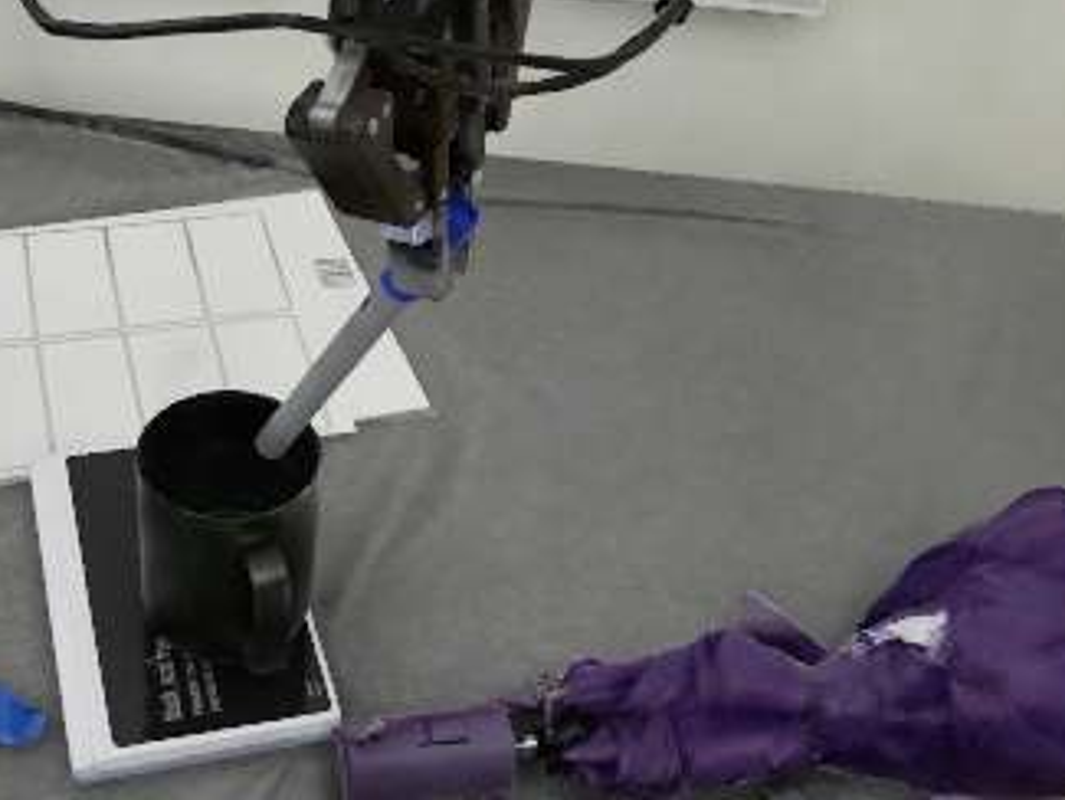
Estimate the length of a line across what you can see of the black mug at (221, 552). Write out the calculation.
Actual span ≈ 12.2 cm
Edges: (213, 661), (234, 390)
Apparent span = √((234 − 213)² + (661 − 390)²) = 272 px
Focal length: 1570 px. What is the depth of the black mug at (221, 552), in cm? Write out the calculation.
Distance = focal length × actual span ÷ apparent span = 1570 × 12.2 ÷ 272 = 70.4 cm
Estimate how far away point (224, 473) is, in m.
0.741
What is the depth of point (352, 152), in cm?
47.0
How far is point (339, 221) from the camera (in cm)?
102.6
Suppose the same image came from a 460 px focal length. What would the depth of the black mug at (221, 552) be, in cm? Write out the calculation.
Distance = focal length × actual span ÷ apparent span = 460 × 12.2 ÷ 272 = 20.6 cm
